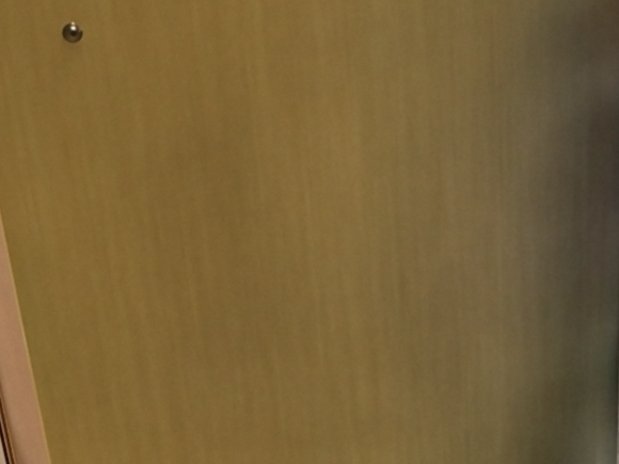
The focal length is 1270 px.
Can you tell how far the surface at (96, 19) is from the camera? Measure in centimetres.
Answer: Roughly 66 centimetres.
Estimate how far from the lens the surface at (314, 99) is. Measure in centimetres.
Answer: Roughly 72 centimetres.
Ranking the surface at (534, 365) and the surface at (90, 274) by distance from the camera, which comes out farther?
Answer: The surface at (534, 365).
hey which is further back, the surface at (386, 204) or the surface at (51, 0)
Answer: The surface at (386, 204).
is the surface at (225, 46) further away than 90 centimetres from cam
Answer: No.
I'm wondering how far the surface at (314, 99) is from the surface at (51, 0). Measure in centimetres.
Answer: Roughly 15 centimetres.
